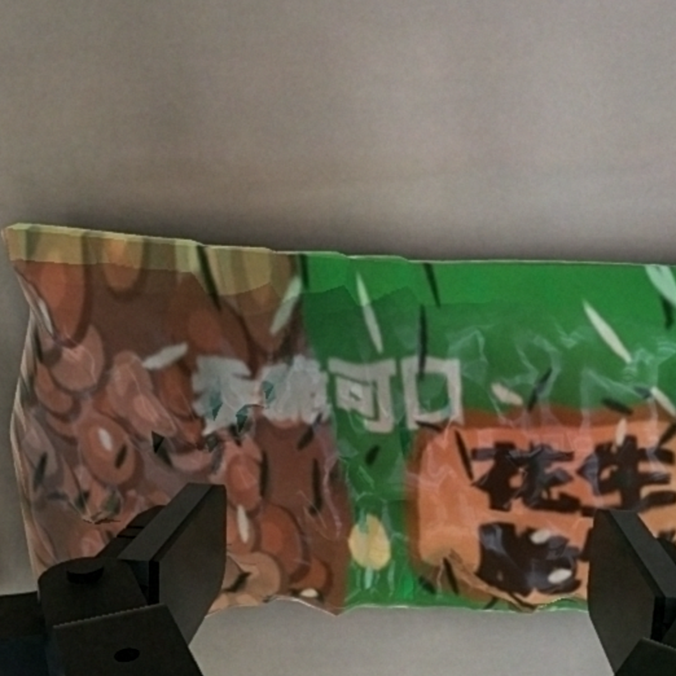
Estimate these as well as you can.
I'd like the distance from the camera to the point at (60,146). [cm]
20.9

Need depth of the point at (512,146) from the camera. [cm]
19.5

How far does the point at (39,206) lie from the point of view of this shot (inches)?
8.3

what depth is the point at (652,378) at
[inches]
6.8

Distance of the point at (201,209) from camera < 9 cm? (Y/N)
N

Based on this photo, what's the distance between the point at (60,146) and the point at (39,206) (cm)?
1.8

